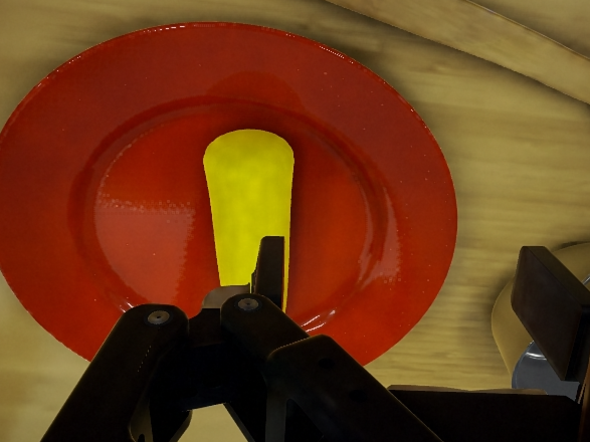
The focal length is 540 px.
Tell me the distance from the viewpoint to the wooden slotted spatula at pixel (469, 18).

Depth: 24.7 cm.

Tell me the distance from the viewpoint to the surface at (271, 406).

Depth: 10.1 cm.

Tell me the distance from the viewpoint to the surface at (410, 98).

Depth: 28.0 cm.

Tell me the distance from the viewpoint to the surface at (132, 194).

Depth: 30.4 cm.

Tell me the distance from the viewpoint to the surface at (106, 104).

Depth: 25.9 cm.

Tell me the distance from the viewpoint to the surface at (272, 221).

Depth: 27.3 cm.

